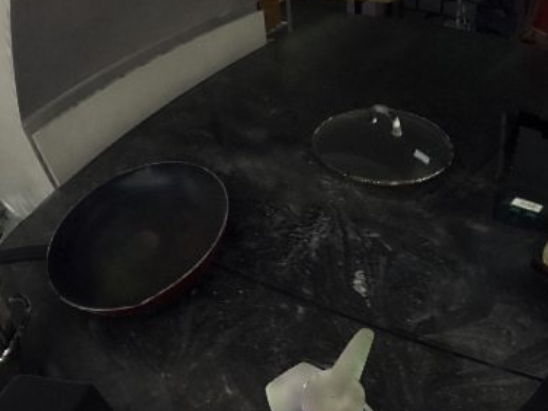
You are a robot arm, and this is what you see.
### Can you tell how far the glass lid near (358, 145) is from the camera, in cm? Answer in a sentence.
The distance between the lens and the glass lid near (358, 145) is 54.6 centimetres.

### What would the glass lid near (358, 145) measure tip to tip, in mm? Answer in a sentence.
A ruler laid along the glass lid near (358, 145) would read about 235 millimetres.

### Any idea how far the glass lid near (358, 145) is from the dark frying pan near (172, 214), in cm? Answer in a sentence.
Taking depth into account, the glass lid near (358, 145) and the dark frying pan near (172, 214) are 29.6 centimetres apart.

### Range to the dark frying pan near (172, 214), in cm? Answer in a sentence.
From where the picture was taken, the dark frying pan near (172, 214) is about 49.5 centimetres away.

